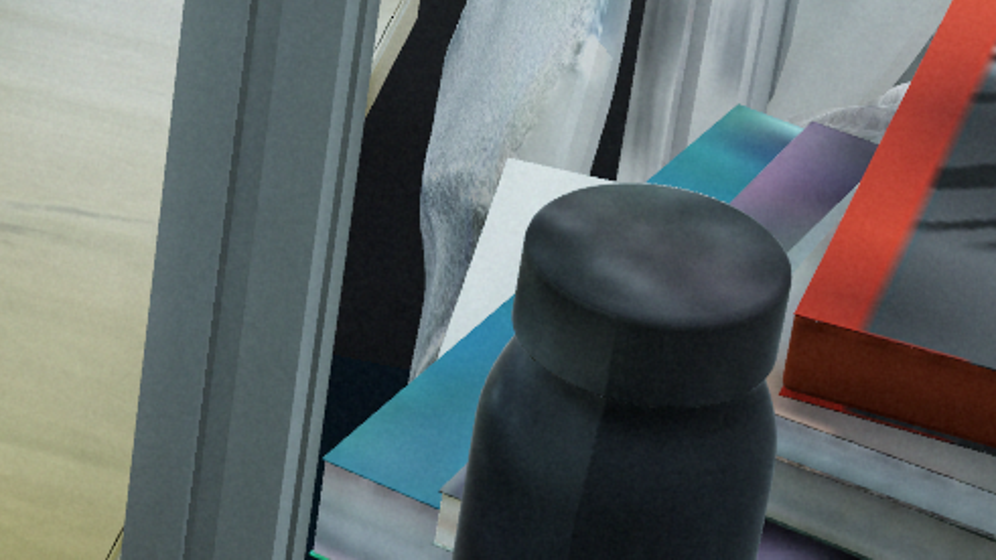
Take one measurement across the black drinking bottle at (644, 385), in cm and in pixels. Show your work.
True size ~ 7.2 cm
Opposite edges: (495, 361), (772, 407)
Apparent size = sqrt((772 - 495)**2 + (407 - 361)**2) = 281 px
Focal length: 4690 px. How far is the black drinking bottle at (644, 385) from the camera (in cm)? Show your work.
Depth = focal length * true size / apparent size = 4690 * 7.2 / 281 = 120.2 cm
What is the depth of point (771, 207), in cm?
148.5
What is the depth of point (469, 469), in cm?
121.7
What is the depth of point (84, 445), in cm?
139.6
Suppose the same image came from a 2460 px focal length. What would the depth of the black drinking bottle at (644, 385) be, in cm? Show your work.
Depth = focal length * true size / apparent size = 2460 * 7.2 / 281 = 63.0 cm
